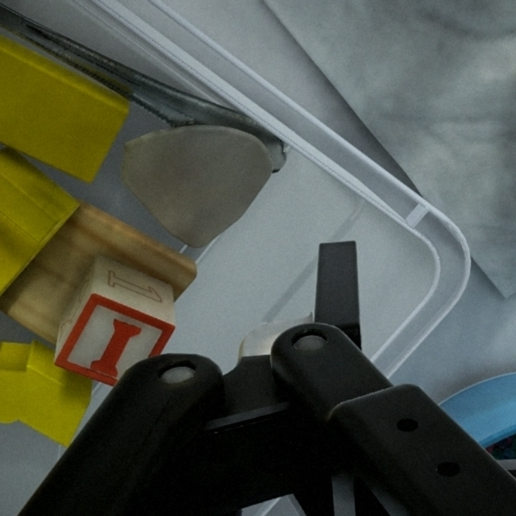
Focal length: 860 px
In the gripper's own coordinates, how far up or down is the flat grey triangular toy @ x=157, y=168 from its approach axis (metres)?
0.017 metres down
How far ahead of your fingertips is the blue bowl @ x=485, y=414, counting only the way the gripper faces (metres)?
About 0.125 metres
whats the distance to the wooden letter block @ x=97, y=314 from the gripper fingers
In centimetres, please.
About 15.7 centimetres
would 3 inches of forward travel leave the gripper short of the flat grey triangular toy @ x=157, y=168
Yes
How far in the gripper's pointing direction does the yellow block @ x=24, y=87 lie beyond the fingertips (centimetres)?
About 10.9 centimetres
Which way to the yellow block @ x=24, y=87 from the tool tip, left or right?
Left
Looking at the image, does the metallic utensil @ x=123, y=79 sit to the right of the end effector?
No
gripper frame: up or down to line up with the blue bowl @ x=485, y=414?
Down
